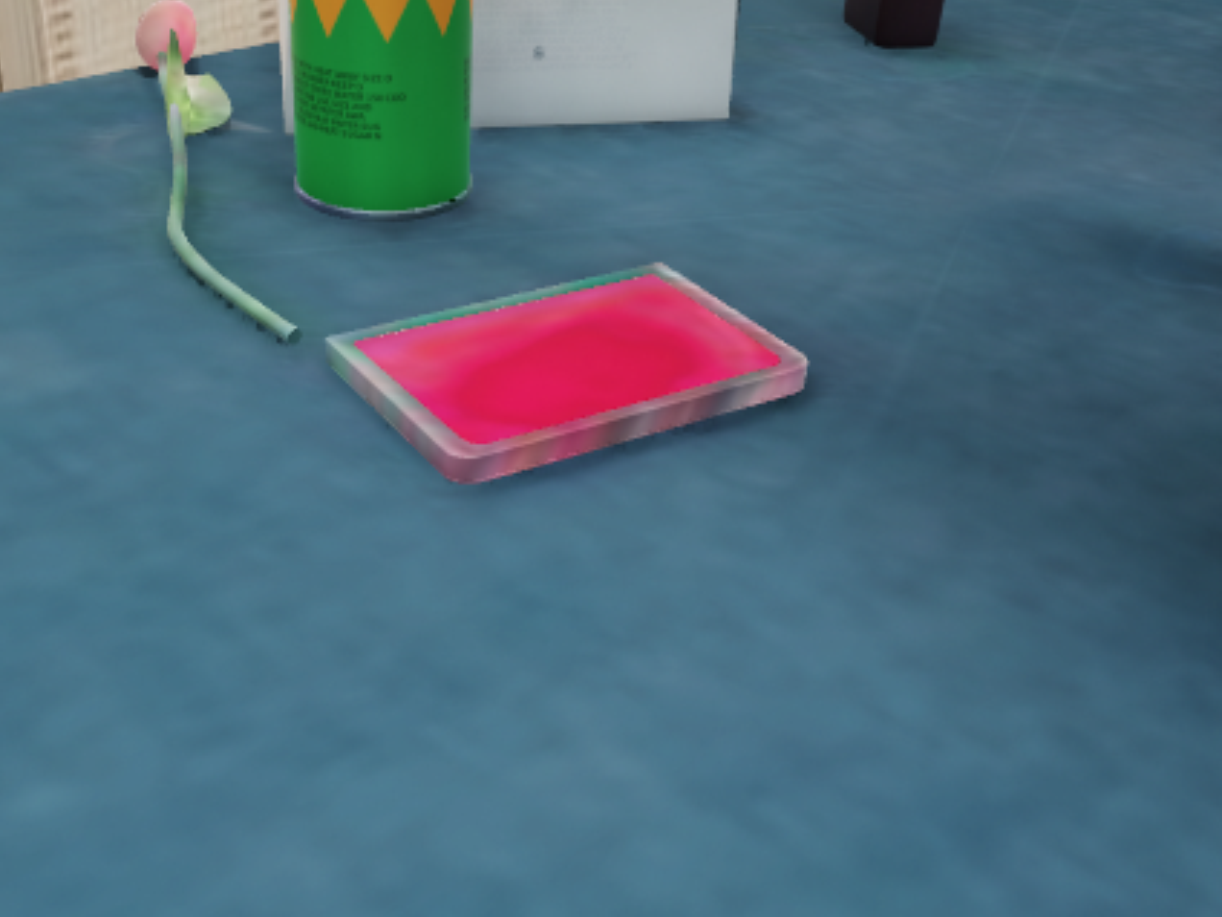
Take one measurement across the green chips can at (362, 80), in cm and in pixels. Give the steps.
Actual size: about 7.0 cm
Opposite edges: (291, 80), (471, 80)
Size in pixels = 471 - 291 = 180 px
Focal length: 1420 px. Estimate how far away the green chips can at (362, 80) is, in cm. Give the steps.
Distance = focal length * actual size / size in pixels = 1420 * 7.0 / 180 = 55.2 cm
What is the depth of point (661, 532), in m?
0.38
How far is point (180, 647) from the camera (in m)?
0.34
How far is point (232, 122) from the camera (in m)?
0.65
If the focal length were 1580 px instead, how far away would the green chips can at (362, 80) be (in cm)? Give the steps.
Distance = focal length * actual size / size in pixels = 1580 * 7.0 / 180 = 61.4 cm
